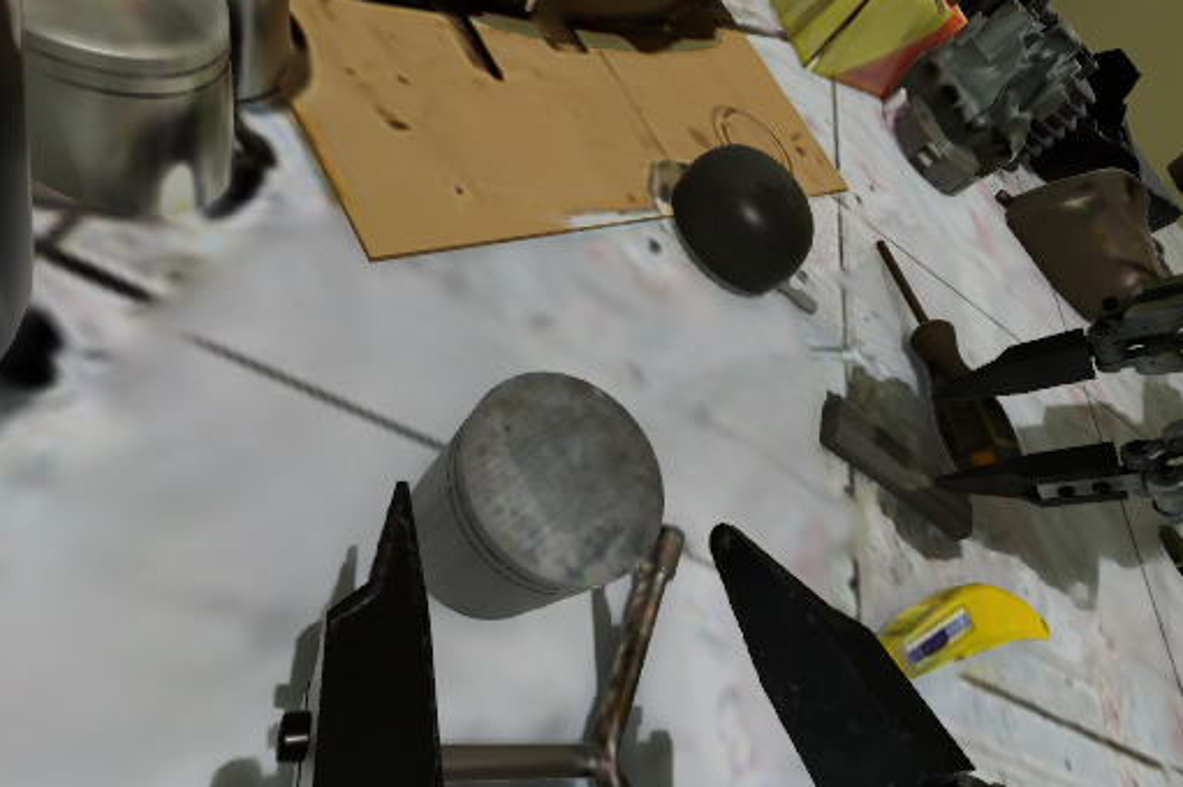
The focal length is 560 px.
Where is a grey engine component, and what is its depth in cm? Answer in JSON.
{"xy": [978, 100], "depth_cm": 46.2}
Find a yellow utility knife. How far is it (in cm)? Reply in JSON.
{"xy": [927, 630], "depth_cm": 23.8}
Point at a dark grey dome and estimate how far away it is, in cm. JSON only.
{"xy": [725, 223], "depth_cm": 26.3}
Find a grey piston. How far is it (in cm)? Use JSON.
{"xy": [540, 491], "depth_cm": 12.1}
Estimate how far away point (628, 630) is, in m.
0.18
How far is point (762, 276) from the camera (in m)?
0.28
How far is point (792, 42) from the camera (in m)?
0.47
